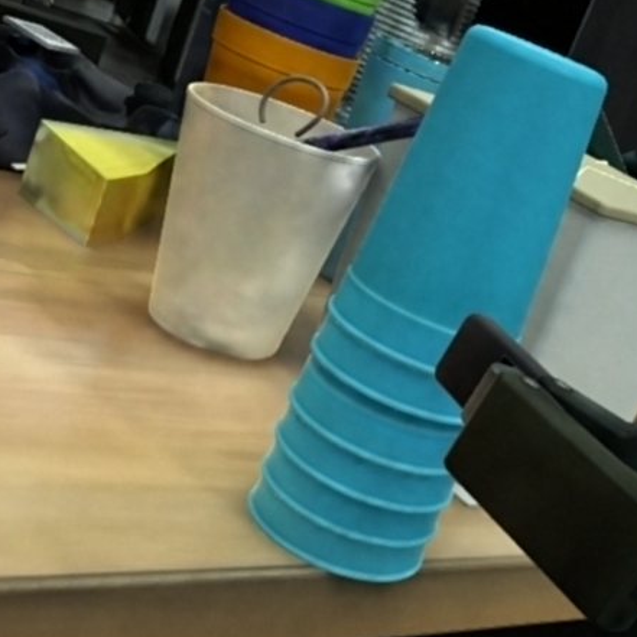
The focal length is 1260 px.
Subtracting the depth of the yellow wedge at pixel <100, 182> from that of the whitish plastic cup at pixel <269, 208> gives -113 millimetres.
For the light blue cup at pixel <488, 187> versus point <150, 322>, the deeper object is point <150, 322>.
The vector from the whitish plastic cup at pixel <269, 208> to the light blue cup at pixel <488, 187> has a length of 192 millimetres.
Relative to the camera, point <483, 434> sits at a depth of 280 millimetres.
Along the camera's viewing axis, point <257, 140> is 595 millimetres out.
